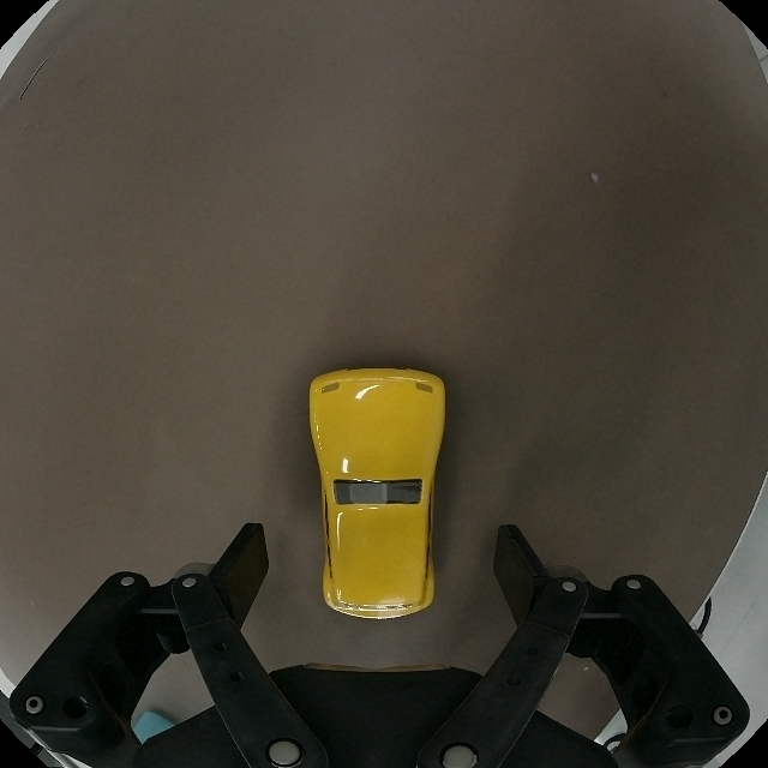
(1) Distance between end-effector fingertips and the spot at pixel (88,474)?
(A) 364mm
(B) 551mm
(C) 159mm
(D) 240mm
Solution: C
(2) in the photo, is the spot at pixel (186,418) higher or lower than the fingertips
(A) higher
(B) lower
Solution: A
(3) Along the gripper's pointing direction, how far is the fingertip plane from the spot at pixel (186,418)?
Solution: 10mm
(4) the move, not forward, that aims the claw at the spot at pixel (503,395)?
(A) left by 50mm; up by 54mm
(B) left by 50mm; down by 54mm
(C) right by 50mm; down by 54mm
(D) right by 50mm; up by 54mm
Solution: D
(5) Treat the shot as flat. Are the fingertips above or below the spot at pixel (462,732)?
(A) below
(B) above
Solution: B
